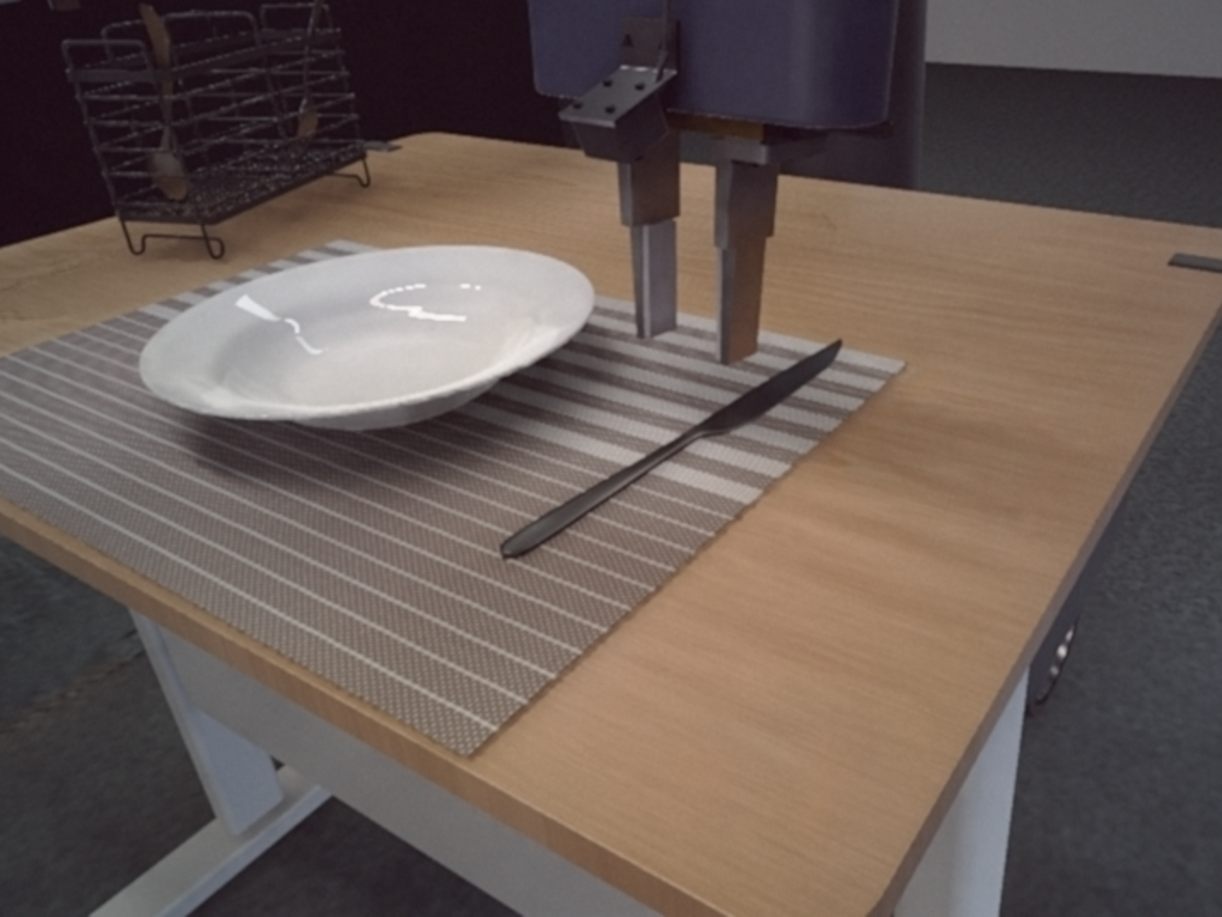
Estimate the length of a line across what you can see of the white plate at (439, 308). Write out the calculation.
Physical size: about 20.3 cm
Edges: (140, 373), (593, 308)
Apparent size = sqrt((593 - 140)^2 + (373 - 308)^2) = 458 px
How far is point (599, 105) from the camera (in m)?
0.347
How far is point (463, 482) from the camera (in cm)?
42.1
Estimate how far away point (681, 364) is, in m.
0.514
